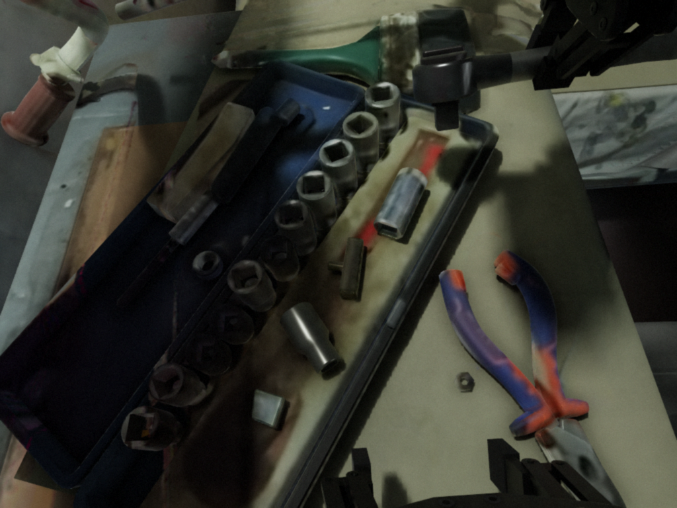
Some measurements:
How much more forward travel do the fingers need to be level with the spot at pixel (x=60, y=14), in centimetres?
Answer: approx. 9.2 cm
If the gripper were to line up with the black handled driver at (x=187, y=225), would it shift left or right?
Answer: left
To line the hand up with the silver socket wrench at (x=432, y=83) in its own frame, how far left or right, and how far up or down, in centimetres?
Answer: 1.0 cm right, 18.5 cm up
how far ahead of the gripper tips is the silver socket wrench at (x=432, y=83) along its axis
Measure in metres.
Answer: approx. 0.020 m
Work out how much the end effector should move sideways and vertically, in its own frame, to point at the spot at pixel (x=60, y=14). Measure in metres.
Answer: 0.229 m left, 0.266 m up
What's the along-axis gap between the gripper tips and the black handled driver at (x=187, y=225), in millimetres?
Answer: approx. 101 mm
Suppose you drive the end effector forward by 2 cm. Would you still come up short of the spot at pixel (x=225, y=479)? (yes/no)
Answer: yes
